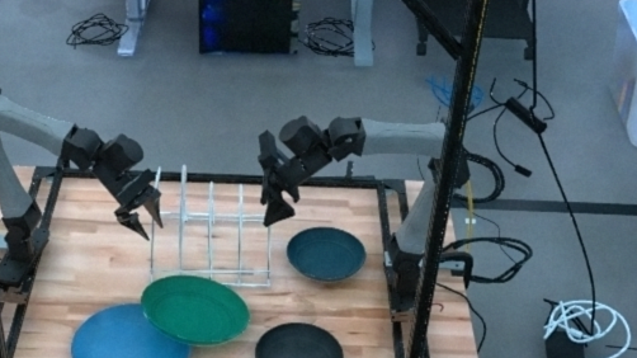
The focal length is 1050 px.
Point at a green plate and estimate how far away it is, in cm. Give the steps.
Pixel: (206, 305)
Endpoints: (143, 311), (248, 311)
Span in pixels = 248 - 143 = 105 px
True span ≈ 24.3 cm
Distance = focal length · true span / span in pixels = 1050 · 24.3 / 105 = 243.0 cm
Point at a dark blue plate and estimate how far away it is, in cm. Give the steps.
Pixel: (328, 264)
Endpoints: (287, 255), (366, 255)
Span in pixels = 366 - 287 = 79 px
True span ≈ 19.3 cm
Distance = focal length · true span / span in pixels = 1050 · 19.3 / 79 = 256.5 cm
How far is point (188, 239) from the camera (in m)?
2.642
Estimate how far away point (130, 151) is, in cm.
222.8
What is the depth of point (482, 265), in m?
3.773
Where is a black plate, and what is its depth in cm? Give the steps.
Pixel: (302, 351)
Endpoints: (255, 356), (343, 356)
Span in pixels = 343 - 255 = 88 px
True span ≈ 19.4 cm
Distance = focal length · true span / span in pixels = 1050 · 19.4 / 88 = 231.5 cm
